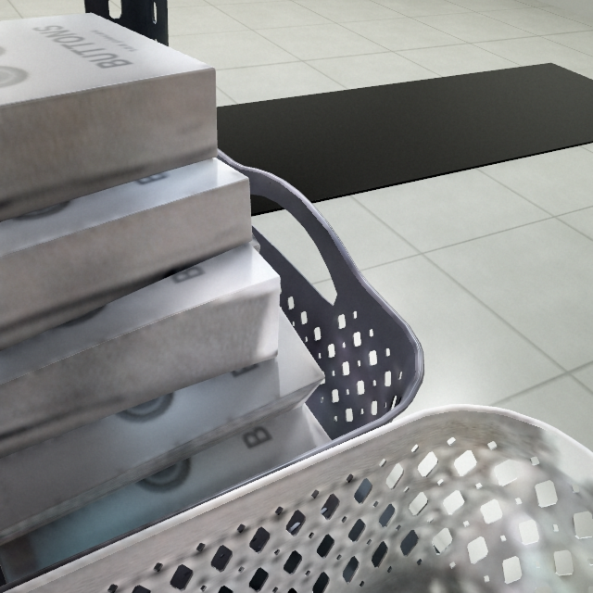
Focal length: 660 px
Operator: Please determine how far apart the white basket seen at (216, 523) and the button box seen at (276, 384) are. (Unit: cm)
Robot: Approximately 5.3 cm.
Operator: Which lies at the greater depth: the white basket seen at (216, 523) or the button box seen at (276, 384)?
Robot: The button box.
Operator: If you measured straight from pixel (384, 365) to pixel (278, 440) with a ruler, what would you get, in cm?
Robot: Approximately 5.3 cm.
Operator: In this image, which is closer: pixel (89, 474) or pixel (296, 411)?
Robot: Pixel (89, 474).
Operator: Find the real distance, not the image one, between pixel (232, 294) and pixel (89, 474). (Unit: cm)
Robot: Approximately 6.4 cm.
